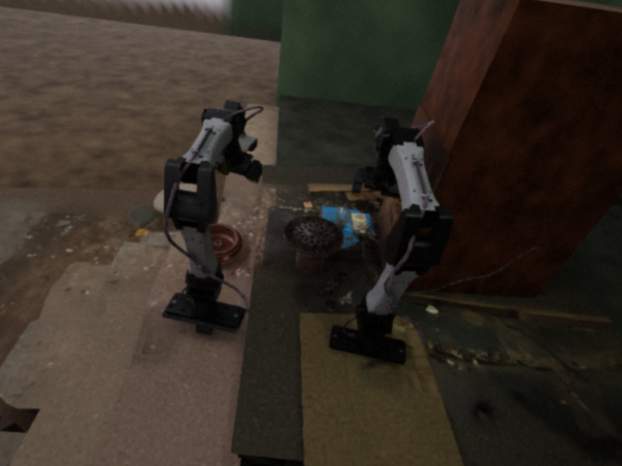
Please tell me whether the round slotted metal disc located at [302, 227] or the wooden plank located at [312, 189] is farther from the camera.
wooden plank
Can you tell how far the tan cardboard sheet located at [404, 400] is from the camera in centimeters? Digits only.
88.2
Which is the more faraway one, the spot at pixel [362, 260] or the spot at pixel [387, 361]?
spot at pixel [362, 260]
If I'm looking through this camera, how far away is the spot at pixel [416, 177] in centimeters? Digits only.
72.1
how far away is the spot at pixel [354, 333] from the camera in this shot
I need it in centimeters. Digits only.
100.3
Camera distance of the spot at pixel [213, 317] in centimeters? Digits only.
99.9
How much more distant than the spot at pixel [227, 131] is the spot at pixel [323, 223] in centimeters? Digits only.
36.3
